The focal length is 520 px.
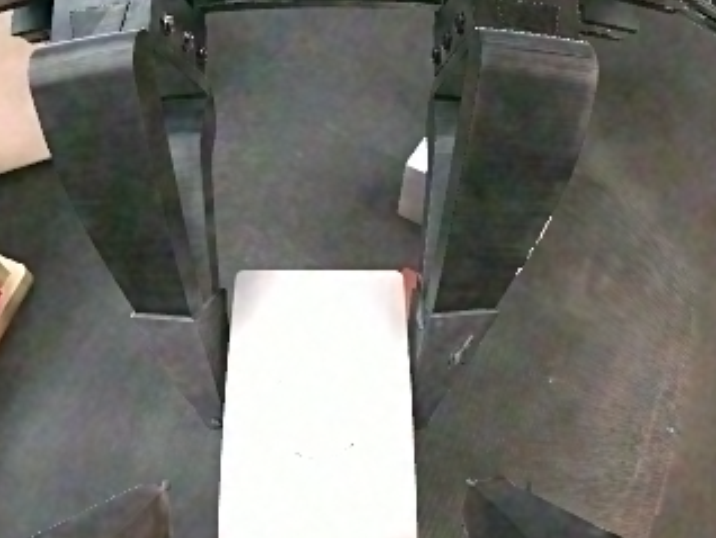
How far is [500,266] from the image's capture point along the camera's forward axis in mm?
87

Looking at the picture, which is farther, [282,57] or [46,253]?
[282,57]

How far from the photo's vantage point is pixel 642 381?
21.1 cm

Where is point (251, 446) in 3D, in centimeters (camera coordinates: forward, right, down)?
(8.8, -1.9, 3.2)

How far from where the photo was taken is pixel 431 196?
4.26 inches

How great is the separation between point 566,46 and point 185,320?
7.9 centimetres

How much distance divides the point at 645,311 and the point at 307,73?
0.779 feet

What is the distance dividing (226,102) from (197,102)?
0.195 m

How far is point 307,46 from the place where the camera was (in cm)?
32.4

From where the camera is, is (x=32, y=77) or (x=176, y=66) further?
(x=176, y=66)

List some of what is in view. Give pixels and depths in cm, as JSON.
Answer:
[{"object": "white rectangular block", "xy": [287, 536], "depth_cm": 8.0}]

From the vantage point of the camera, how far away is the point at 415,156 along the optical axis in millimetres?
222

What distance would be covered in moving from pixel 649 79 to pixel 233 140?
0.304 m

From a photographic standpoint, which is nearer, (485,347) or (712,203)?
(485,347)

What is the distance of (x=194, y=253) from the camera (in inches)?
4.13

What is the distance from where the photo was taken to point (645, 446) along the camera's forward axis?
0.640 feet

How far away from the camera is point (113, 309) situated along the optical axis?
21.9 cm

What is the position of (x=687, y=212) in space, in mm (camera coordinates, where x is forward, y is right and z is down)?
(266, 197, -37)
